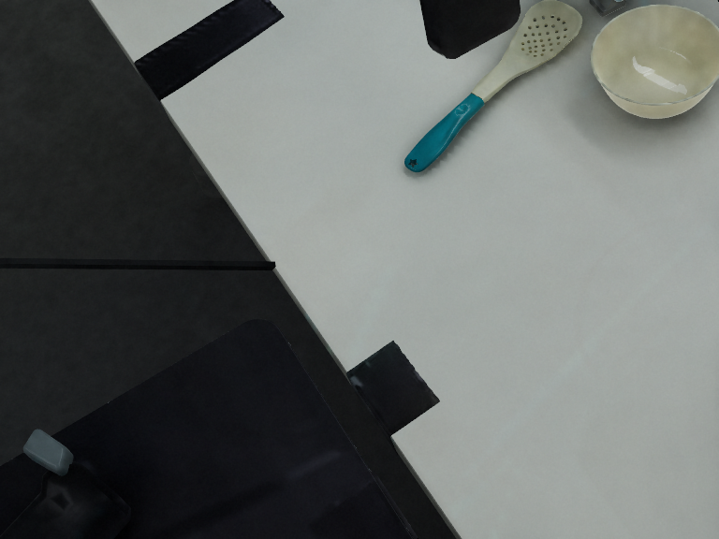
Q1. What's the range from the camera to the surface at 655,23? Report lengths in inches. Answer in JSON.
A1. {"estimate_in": 28.5}

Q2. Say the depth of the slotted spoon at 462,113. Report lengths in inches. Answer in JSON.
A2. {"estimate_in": 28.9}

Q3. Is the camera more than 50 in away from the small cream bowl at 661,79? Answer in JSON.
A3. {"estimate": false}

